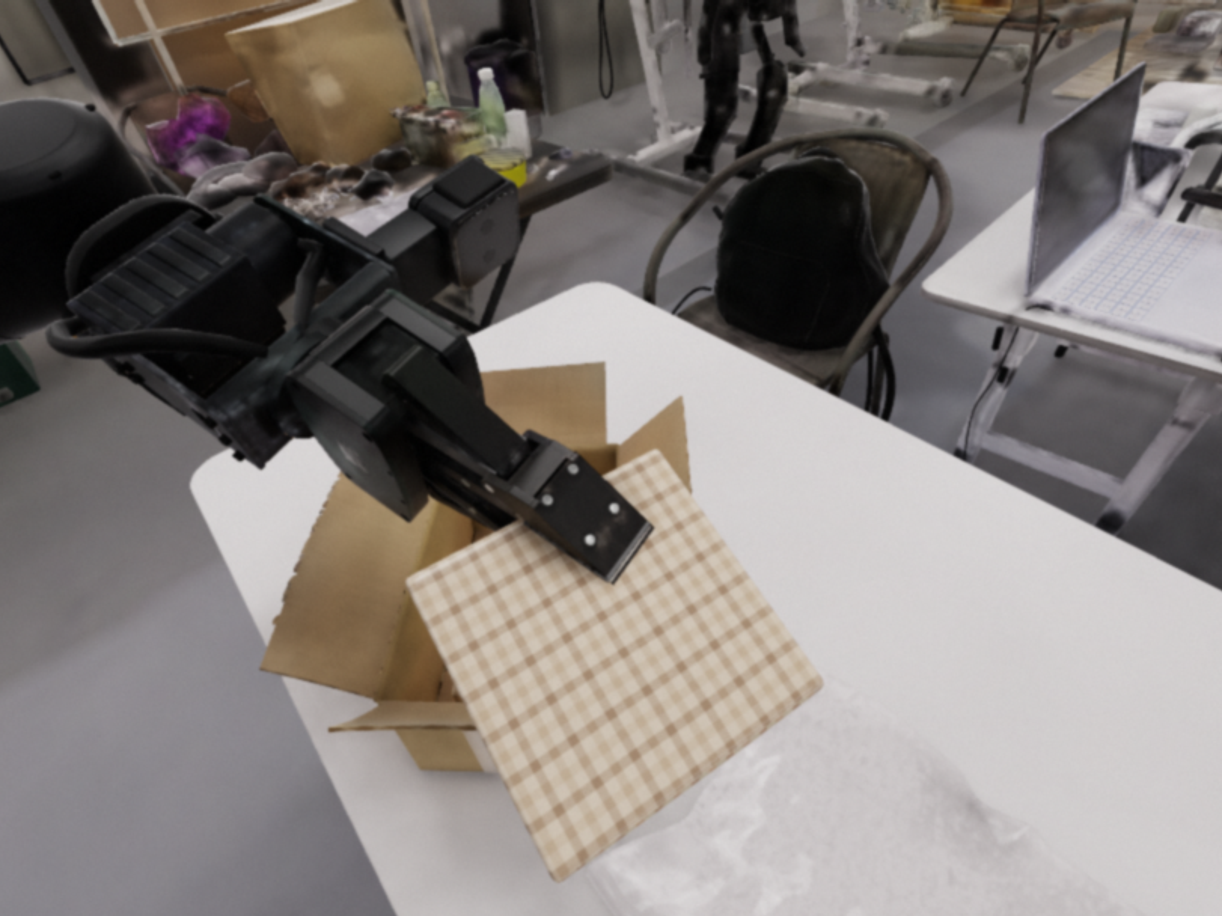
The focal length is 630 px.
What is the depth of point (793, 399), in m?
0.685
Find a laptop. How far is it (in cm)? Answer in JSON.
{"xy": [1084, 280], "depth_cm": 94.5}
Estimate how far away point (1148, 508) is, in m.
1.481
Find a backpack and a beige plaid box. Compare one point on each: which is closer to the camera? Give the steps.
Backpack: at (793, 268), depth ≈ 127.7 cm
Beige plaid box: at (695, 678), depth ≈ 20.0 cm
Depths: 20.0 < 127.7
Closer: beige plaid box
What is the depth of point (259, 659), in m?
1.461
